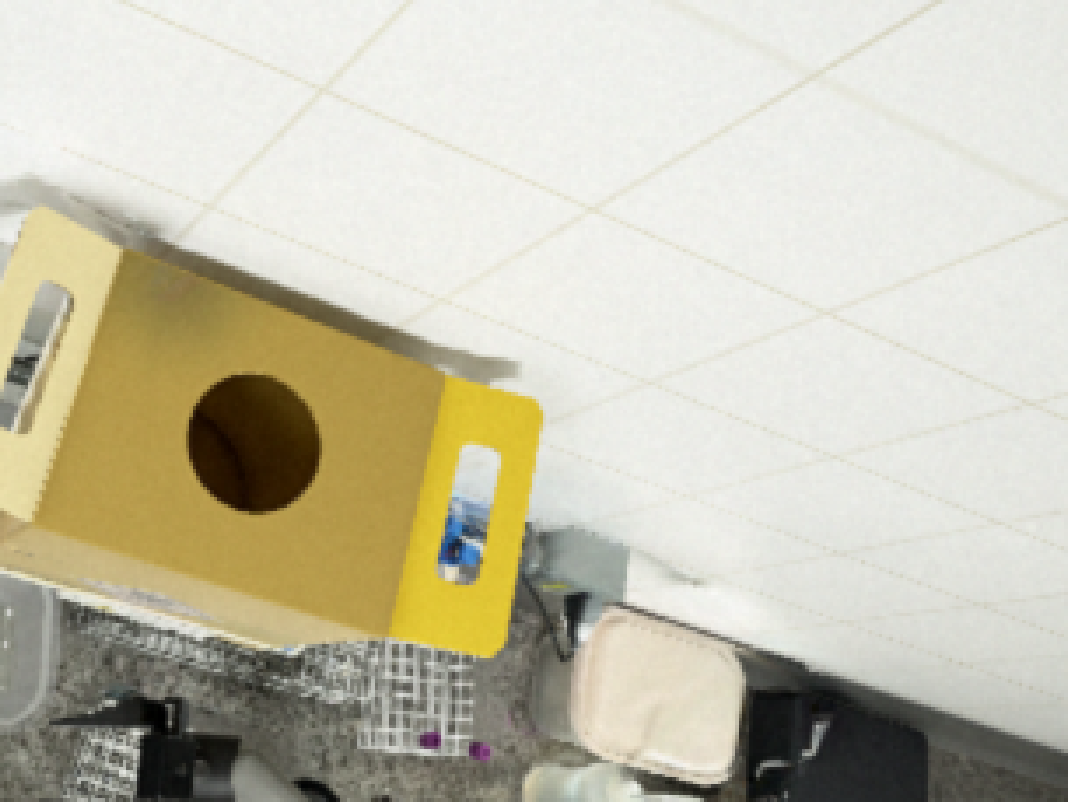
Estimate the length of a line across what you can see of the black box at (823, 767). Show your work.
True size: about 21.7 cm
Edges: (749, 746), (927, 797)
Size in pixels = sqrt((927 - 749)^2 + (797 - 746)^2) = 185 px
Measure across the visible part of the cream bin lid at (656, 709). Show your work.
True size: about 15.2 cm
Edges: (640, 769), (679, 627)
Size in pixels = sqrt((679 - 640)^2 + (769 - 627)^2) = 147 px
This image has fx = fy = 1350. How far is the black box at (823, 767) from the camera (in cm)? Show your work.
Distance from the camera = focal length * true size / size in pixels = 1350 * 21.7 / 185 = 158.4 cm
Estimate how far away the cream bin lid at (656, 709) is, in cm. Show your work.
Distance from the camera = focal length * true size / size in pixels = 1350 * 15.2 / 147 = 139.6 cm
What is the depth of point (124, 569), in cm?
78.7
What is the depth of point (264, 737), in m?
1.331
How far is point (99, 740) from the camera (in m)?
1.213
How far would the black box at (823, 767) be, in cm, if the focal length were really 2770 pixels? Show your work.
Distance from the camera = focal length * true size / size in pixels = 2770 * 21.7 / 185 = 324.9 cm
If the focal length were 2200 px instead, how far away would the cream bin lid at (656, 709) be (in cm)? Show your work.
Distance from the camera = focal length * true size / size in pixels = 2200 * 15.2 / 147 = 227.5 cm
